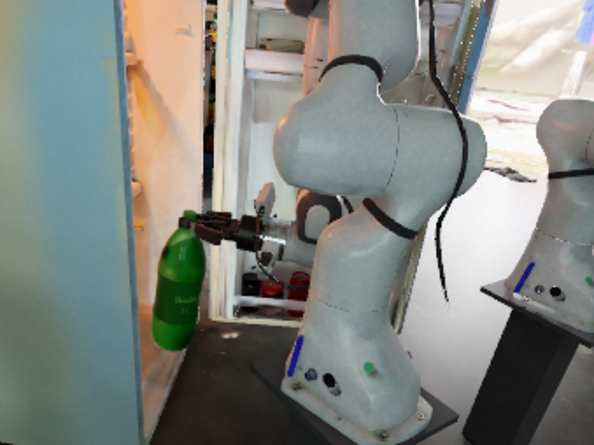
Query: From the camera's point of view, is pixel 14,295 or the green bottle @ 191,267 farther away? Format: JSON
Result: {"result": "green bottle @ 191,267"}
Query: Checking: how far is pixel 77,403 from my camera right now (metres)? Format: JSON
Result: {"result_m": 0.946}
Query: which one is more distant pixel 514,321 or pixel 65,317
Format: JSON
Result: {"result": "pixel 514,321"}
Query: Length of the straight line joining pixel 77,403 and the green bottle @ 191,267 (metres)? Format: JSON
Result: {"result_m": 0.362}
